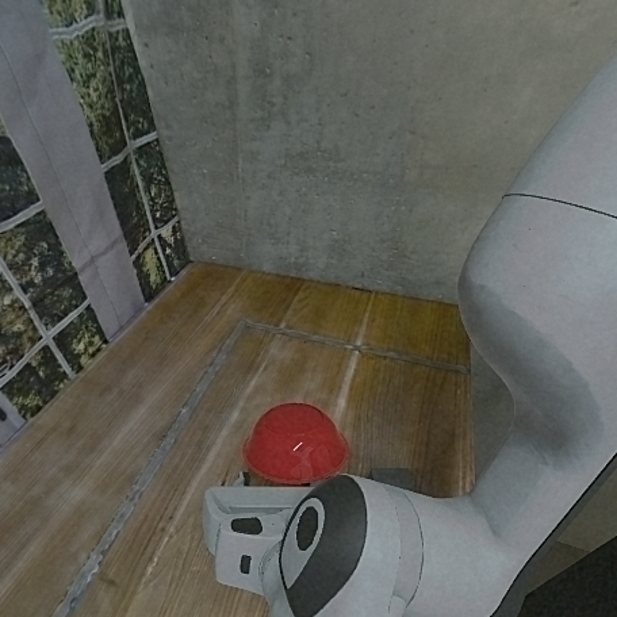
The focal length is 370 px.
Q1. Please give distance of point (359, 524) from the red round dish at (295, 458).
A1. 252 mm

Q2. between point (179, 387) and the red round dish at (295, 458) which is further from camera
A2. point (179, 387)

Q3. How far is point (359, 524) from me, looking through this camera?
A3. 253 mm

